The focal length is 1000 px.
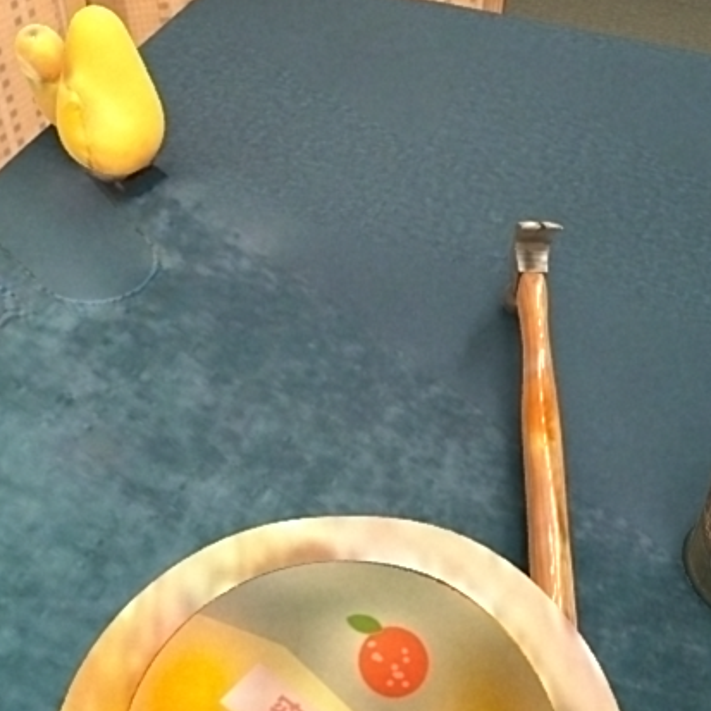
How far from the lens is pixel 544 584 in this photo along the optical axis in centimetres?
48.8

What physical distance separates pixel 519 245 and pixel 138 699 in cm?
50.8

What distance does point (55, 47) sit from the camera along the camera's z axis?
29.49 inches

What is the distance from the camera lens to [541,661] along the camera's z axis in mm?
165

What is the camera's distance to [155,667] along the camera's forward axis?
0.165 m

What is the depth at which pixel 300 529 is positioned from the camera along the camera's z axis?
0.611 feet

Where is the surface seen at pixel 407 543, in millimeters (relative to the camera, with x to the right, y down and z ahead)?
(10, 35, 183)

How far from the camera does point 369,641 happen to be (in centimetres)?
16.8

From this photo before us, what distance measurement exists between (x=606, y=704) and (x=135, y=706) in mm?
77

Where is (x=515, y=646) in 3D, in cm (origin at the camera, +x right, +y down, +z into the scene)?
(2.8, 5.0, 16.8)

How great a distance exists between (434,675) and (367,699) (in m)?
0.012

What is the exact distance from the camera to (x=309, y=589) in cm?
17.6

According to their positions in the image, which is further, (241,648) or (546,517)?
(546,517)

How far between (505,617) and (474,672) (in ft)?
0.040

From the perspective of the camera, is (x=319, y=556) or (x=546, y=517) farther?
(x=546, y=517)

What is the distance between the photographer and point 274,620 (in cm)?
17.1
